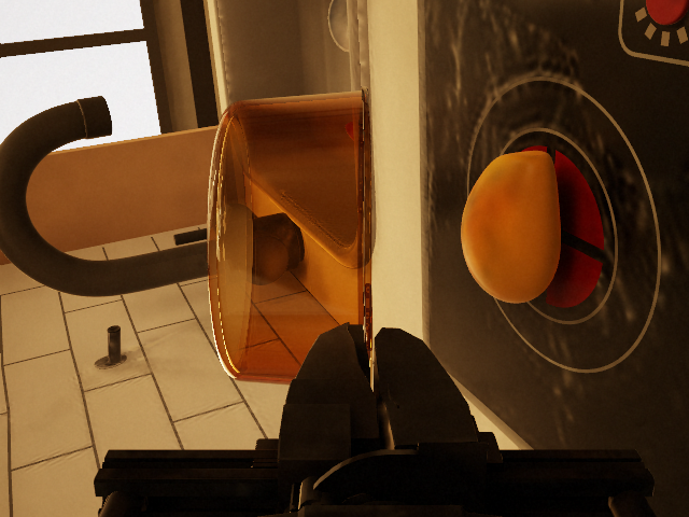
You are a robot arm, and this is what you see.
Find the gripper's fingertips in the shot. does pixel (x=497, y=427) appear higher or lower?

lower

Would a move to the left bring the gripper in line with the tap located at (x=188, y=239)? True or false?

true

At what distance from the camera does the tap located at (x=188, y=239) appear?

about 497 mm

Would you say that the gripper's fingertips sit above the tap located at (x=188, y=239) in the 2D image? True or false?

false

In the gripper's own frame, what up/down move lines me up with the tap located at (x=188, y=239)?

down by 69 mm

